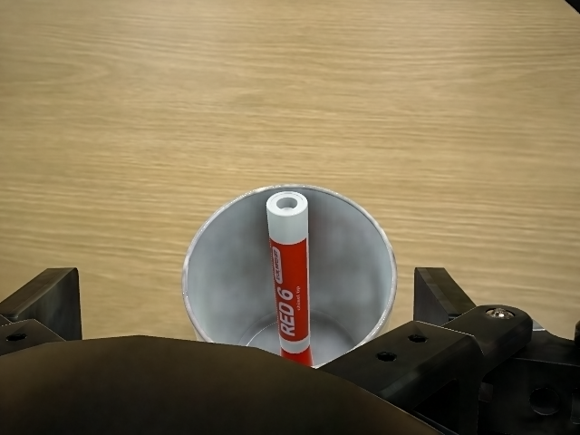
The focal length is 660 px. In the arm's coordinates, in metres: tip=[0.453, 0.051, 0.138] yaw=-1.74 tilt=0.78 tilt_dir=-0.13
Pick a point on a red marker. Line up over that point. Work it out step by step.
Red marker: at (287, 277)
Spot straight below the gripper: (272, 402)
Error right in the picture ~ 0.006 m
Error up in the picture ~ 0.062 m
Picture right, in the arm's axes = (cos(yaw), sin(yaw)) = (cos(-1.74), sin(-1.74)) = (-0.168, -0.986)
Picture up, in the arm's axes = (-sin(yaw), cos(yaw)) = (0.986, -0.168)
Move = error right * picture right + error up * picture up = 0.006 * (-0.168, -0.986) + 0.062 * (0.986, -0.168) = (0.060, -0.016) m
Goal = tip + move = (0.453, 0.051) + (0.060, -0.016) = (0.513, 0.035) m
Distance to move = sqrt(0.060**2 + (-0.016)**2) = 0.062 m
Already lined up (within 0.02 m)? 0.062 >= 0.02, so no
